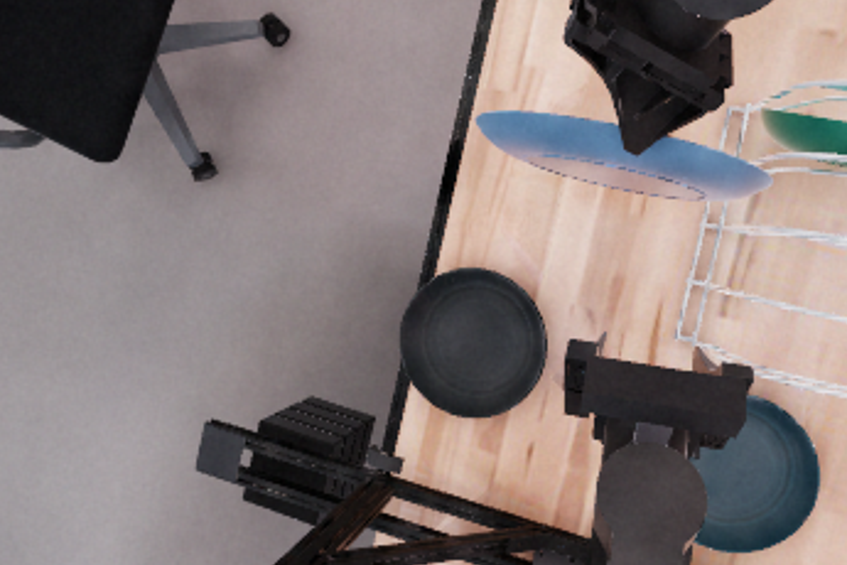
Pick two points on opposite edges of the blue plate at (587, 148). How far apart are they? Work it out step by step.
Real span ≈ 23.8 cm
Edges: (479, 125), (763, 189)
Apparent span = √((763 - 479)² + (189 - 125)²) = 291 px
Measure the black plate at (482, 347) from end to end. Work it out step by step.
Real span ≈ 19.4 cm
Edges: (473, 267), (473, 417)
Apparent span = 417 - 267 = 150 px
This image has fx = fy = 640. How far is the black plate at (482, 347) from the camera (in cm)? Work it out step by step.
Depth = focal length × real span / apparent span = 640 × 19.4 / 150 = 82.8 cm
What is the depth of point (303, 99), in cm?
172.7
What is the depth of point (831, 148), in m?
0.566
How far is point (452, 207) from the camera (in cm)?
84.3
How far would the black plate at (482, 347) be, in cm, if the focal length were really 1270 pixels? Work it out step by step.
Depth = focal length × real span / apparent span = 1270 × 19.4 / 150 = 164.3 cm
